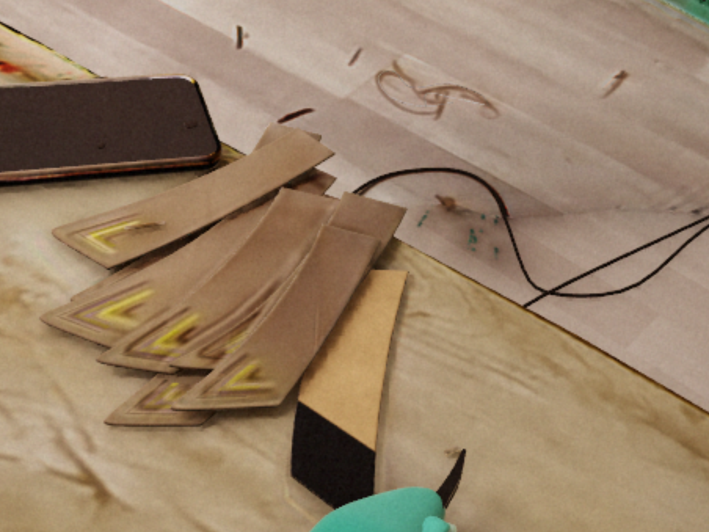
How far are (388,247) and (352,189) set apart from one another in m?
0.838

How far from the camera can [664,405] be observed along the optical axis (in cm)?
77.7

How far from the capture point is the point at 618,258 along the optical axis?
1.635m

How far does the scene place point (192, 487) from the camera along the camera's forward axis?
0.707m

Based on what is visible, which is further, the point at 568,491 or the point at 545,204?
the point at 545,204

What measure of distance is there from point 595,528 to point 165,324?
21.9cm

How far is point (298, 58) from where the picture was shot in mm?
1819

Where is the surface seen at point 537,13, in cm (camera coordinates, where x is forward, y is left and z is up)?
(194.1, -21.8, 30.1)

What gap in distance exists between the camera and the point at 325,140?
1.720 metres

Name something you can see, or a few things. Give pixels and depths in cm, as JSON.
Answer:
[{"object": "brown strap", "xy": [162, 339], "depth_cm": 75.7}, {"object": "black phone", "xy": [168, 121], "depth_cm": 87.1}]

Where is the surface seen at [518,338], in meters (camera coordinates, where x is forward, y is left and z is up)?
(0.798, -0.080, -0.035)

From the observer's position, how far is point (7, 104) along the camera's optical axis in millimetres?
865

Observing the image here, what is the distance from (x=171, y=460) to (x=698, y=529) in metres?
0.236

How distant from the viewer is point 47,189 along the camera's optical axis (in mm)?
835

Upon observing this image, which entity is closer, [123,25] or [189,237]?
[189,237]

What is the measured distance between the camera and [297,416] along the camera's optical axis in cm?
74.1

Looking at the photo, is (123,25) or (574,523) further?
(123,25)

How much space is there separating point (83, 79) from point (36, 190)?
85mm
